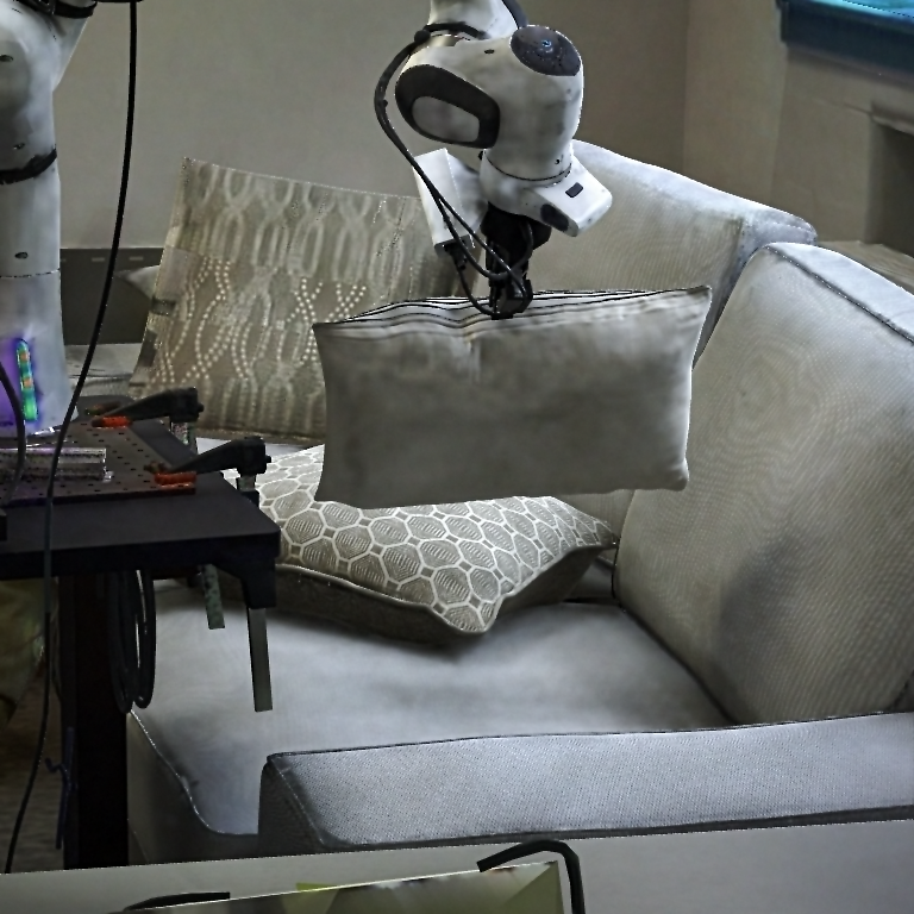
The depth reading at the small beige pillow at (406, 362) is 3.3 meters.
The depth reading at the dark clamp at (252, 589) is 3.0 meters.
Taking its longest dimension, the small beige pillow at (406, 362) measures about 0.4 meters.
